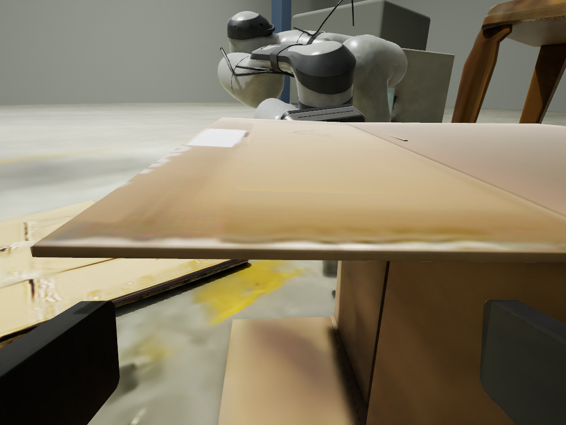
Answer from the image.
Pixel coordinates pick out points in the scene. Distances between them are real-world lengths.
distance from the point at (501, 310) to the point at (527, 20) is roughly 65.0 cm
From where the picture was taken, the point at (527, 20) is about 50.4 cm away.
The Euclidean distance from the point at (305, 31) to the point at (203, 328) measures 74.4 cm.
